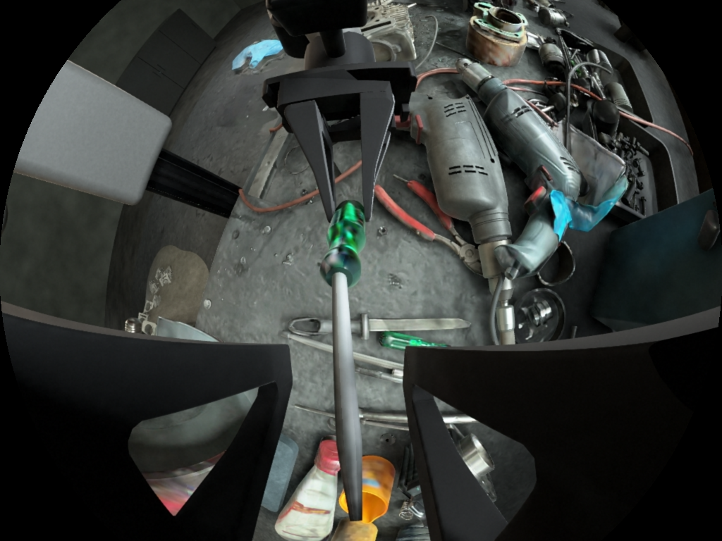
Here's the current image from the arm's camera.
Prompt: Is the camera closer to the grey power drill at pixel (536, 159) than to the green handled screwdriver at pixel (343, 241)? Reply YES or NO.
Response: NO

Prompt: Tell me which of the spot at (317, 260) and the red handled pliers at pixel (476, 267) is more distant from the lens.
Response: spot at (317, 260)

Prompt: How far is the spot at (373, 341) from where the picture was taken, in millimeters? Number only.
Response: 289

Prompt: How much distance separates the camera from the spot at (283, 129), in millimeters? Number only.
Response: 363

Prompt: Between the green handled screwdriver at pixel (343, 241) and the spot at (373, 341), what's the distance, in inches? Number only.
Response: 8.0

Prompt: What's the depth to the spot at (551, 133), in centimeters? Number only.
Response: 20.7

